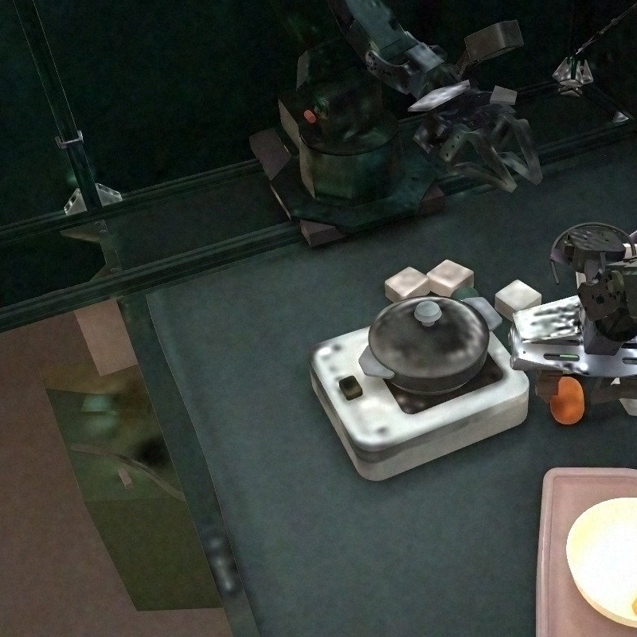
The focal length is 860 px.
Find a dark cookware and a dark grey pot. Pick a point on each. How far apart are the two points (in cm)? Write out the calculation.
Dark cookware: pixel (457, 330), depth ≈ 81.9 cm
Dark grey pot: pixel (412, 383), depth ≈ 80.2 cm
Gap in the image plane ≈ 6.5 cm
Depth gap = 81.9 - 80.2 = 1.7 cm
Distance = sqrt(gap in the image plane^2 + depth gap^2) = sqrt(6.5^2 + 1.7^2) = 6.7 cm
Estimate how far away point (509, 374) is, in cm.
84.0
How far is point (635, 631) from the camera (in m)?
0.677
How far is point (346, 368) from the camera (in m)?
0.855
